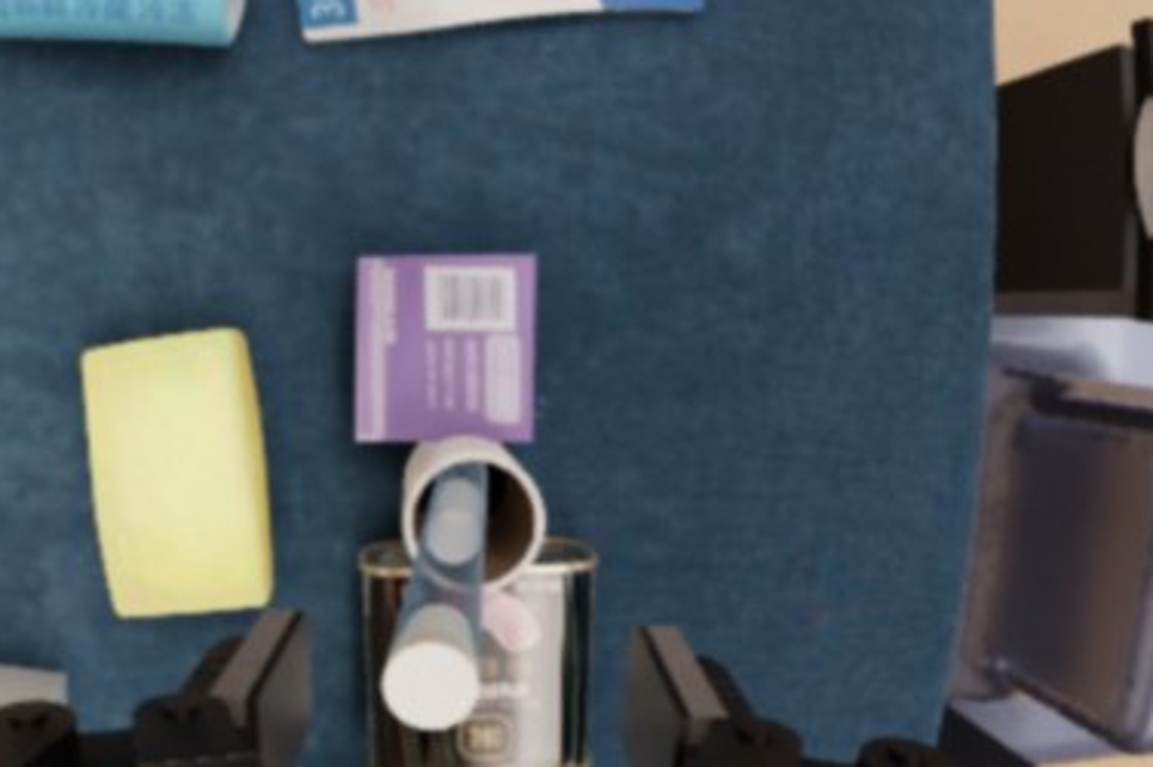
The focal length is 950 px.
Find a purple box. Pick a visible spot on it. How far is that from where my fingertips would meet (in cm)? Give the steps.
Where the fingertips would meet: at (468, 682), depth ≈ 15.3 cm
Purple box: at (424, 351), depth ≈ 34.6 cm
Forward = object depth − fingertip depth = 34.6 − 15.3 = 19.3 cm
Right of the fingertips ≈ -2.2 cm
Down from the fingertips ≈ -9.0 cm
Distance = √(forward² + right² + down²) = √(19.3² + (-2.2)² + (-9.0)²) = 21.4 cm
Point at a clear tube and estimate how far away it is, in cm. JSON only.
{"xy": [458, 529], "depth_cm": 28.0}
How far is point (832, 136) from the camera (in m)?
0.390
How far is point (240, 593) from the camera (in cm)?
36.6
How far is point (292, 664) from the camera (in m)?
0.140
